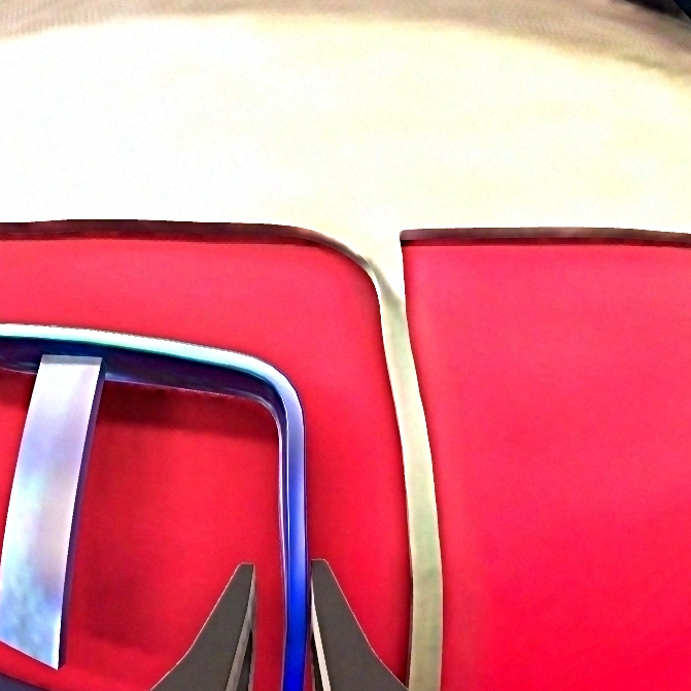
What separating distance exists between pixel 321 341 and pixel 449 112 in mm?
110

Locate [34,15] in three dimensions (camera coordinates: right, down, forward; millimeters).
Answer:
(-186, -191, 179)

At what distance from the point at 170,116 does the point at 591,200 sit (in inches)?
6.79

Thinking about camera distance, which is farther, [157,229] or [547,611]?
[157,229]

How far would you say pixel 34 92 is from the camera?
0.511 ft

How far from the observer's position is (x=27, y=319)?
0.130 metres

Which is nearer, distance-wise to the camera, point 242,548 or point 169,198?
point 242,548

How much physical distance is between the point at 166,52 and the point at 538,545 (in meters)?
0.244

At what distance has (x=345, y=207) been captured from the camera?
0.149 meters

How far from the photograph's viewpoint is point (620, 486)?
0.132 meters

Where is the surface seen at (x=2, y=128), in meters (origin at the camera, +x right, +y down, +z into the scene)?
(-0.152, -0.090, 0.147)

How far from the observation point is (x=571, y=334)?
14.9cm

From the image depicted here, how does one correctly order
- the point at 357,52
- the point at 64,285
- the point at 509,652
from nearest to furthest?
1. the point at 509,652
2. the point at 64,285
3. the point at 357,52

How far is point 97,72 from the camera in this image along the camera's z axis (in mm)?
162

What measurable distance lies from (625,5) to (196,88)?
334mm

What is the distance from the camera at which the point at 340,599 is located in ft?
0.258

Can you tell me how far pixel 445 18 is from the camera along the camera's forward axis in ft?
0.651
